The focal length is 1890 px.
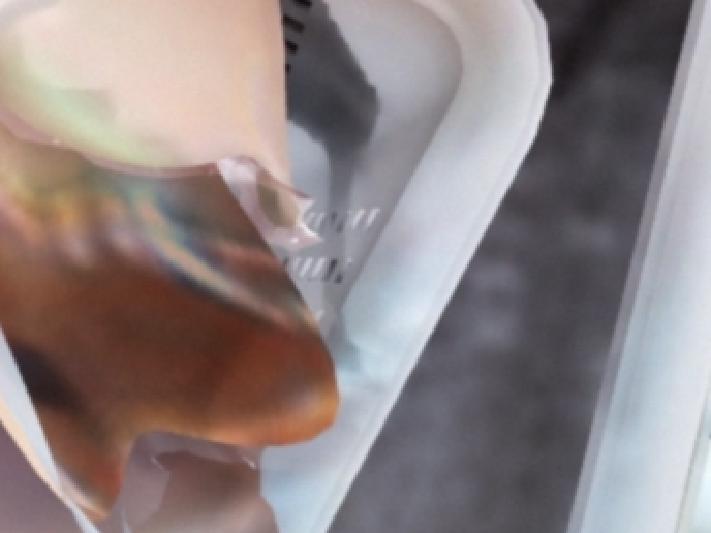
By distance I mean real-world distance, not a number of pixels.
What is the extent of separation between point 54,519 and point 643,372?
11.9 cm

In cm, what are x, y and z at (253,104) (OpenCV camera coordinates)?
(-1.9, -3.0, 35.5)

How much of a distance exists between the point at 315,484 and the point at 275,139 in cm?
6.9

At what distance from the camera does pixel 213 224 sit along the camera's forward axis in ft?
1.241

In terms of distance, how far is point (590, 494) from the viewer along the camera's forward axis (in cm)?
37.9

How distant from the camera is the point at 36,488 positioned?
1.211ft

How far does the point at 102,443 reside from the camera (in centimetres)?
31.4

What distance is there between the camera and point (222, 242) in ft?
1.231

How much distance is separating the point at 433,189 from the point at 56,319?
0.089m

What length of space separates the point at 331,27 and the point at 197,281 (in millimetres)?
82

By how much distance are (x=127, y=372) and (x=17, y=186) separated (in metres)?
0.038

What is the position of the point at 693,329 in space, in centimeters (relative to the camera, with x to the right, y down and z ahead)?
(6.9, 1.3, 38.1)

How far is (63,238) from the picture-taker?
344 millimetres

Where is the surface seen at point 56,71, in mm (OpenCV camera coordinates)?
(-51, -33, 324)

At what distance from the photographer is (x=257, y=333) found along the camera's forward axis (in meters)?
0.360

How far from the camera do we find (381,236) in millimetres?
384

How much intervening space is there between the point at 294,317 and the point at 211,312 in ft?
0.066

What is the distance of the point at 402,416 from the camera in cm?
50.0
